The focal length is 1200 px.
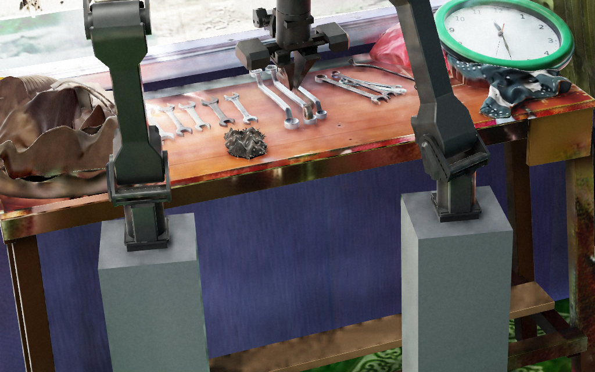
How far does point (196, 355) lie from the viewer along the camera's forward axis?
178.9 cm

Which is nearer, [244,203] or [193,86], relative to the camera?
[193,86]

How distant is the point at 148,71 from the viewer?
7.277 feet

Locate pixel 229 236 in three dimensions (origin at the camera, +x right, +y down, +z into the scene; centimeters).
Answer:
(-14.0, 10.5, 248.9)

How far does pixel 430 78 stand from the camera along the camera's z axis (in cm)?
172.2

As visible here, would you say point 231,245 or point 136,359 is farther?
point 231,245

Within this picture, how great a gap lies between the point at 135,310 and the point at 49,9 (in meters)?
0.881

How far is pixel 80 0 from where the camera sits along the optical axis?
240.4 cm

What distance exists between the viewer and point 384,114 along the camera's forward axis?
6.931 feet

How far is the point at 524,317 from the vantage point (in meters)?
2.667

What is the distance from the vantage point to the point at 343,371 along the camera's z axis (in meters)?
2.658

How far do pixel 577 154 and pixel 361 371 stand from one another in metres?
0.760

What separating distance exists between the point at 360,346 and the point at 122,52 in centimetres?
102.3

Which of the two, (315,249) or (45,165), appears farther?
(315,249)

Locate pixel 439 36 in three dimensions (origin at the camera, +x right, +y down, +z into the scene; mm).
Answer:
(267, -281, 2257)

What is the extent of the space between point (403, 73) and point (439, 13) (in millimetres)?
147

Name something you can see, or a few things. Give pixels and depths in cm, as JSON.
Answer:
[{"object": "dark open end wrench", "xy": [215, 100], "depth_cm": 218.9}, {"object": "polka dot cloth", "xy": [510, 80], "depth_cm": 217.0}, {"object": "shiny open end wrench", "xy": [247, 121], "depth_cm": 210.3}, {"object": "long offset ring wrench", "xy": [290, 123], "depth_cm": 207.1}, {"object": "dark offset ring wrench", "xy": [309, 113], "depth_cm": 195.2}, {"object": "slim open end wrench", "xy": [181, 128], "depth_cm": 208.7}]

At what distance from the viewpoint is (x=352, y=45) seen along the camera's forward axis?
7.655ft
